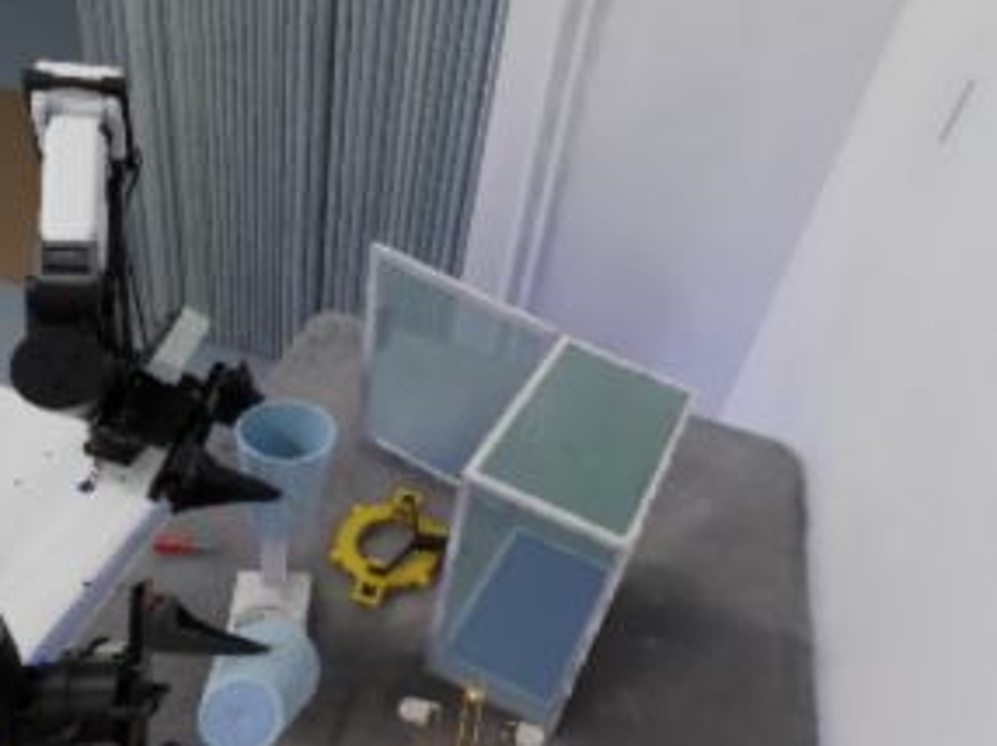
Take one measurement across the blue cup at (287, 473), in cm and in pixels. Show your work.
Physical size ≈ 12.1 cm
Edge pixels: (287, 400), (287, 536)
Size in the image = 536 − 400 = 136 px
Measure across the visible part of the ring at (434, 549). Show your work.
Physical size ≈ 11.9 cm
Edge pixels: (343, 564), (437, 526)
Size in the image = √((437 − 343)² + (564 − 526)²) = 101 px
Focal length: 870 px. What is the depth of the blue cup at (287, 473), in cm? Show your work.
Depth = focal length × physical size / size in the image = 870 × 12.1 / 136 = 77.4 cm
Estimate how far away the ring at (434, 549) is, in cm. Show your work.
Depth = focal length × physical size / size in the image = 870 × 11.9 / 101 = 102.5 cm
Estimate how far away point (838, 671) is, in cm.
96.7
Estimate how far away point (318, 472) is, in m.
0.749
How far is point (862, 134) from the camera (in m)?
1.547
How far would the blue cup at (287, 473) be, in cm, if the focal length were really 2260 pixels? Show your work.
Depth = focal length × physical size / size in the image = 2260 × 12.1 / 136 = 201.1 cm
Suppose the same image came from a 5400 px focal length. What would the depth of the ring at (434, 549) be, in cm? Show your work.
Depth = focal length × physical size / size in the image = 5400 × 11.9 / 101 = 636.2 cm
